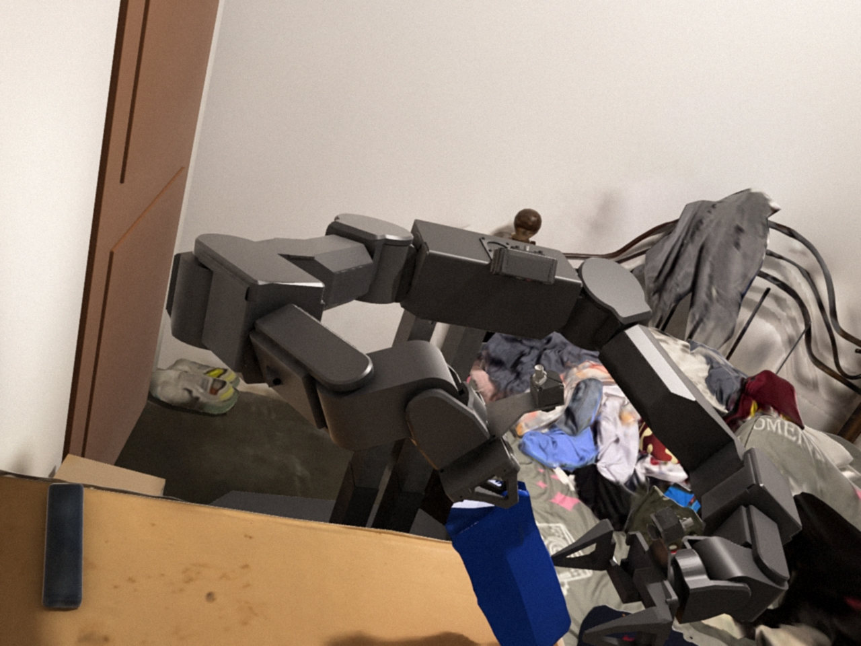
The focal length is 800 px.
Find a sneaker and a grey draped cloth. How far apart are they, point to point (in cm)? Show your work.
Sneaker: pixel (169, 381), depth: about 244.7 cm
Grey draped cloth: pixel (722, 239), depth: about 227.6 cm
Gap across the image: about 168.3 cm
Depth gap = 244.7 - 227.6 = 17.1 cm
Straight-line distance = sqrt(gap across the image^2 + depth gap^2) = sqrt(168.3^2 + 17.1^2) = 169.2 cm
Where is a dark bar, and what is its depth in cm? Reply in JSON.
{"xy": [64, 522], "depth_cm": 86.6}
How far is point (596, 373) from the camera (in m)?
2.053
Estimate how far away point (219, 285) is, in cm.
78.0
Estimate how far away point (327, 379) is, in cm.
65.2
